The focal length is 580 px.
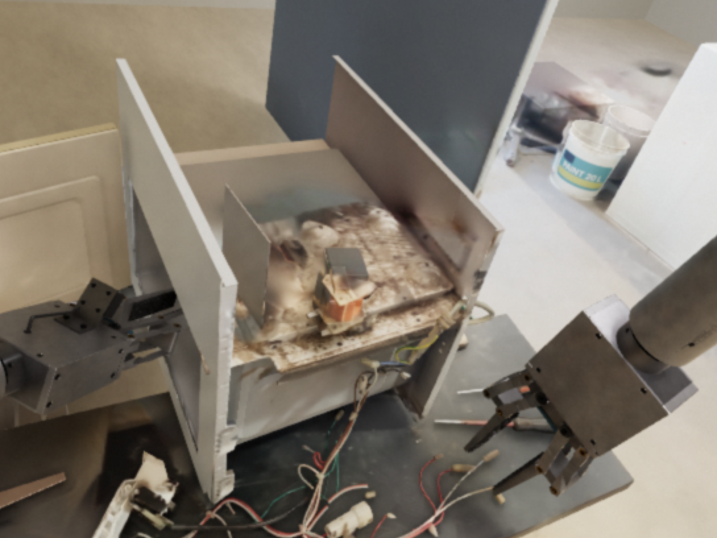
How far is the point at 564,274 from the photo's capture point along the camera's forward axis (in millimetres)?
2318

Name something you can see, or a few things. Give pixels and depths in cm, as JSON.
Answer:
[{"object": "white lamp socket", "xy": [348, 525], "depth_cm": 60.9}, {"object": "electrical component", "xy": [338, 273], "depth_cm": 47.2}]

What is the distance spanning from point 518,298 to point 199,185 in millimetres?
1708

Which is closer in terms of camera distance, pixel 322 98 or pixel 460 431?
pixel 460 431

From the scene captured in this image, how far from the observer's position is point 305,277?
57.3 cm

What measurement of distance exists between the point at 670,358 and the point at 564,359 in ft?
0.26

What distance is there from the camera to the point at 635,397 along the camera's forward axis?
1.230ft

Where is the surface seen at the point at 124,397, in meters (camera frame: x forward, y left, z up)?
(1.577, 0.609, -0.333)

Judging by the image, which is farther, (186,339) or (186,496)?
(186,339)

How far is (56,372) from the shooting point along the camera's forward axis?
434 mm

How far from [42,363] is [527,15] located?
4.191 ft

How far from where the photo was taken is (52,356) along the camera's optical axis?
0.44m

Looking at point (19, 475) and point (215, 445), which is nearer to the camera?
point (215, 445)

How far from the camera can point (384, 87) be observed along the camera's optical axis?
191.3 cm

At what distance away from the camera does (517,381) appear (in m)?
0.47

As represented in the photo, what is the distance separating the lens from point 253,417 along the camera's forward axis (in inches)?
23.26

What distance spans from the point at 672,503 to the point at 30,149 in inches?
70.24

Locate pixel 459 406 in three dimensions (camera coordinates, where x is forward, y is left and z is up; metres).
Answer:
(0.763, -0.131, -0.178)
